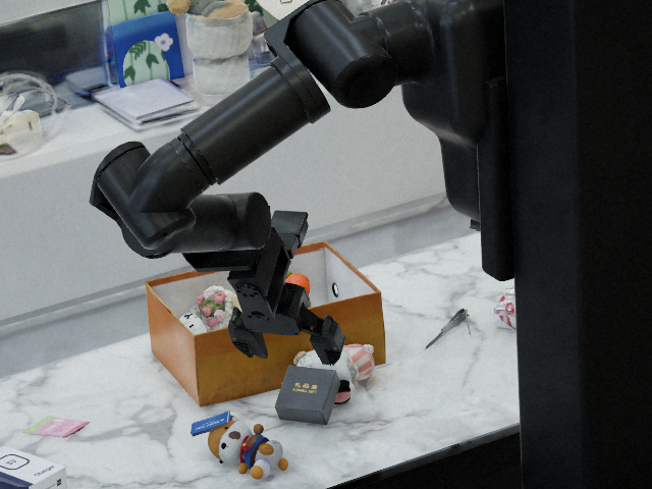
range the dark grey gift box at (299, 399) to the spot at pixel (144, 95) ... 1.54m
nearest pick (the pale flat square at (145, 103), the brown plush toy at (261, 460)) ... the brown plush toy
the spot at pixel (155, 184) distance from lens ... 3.74m
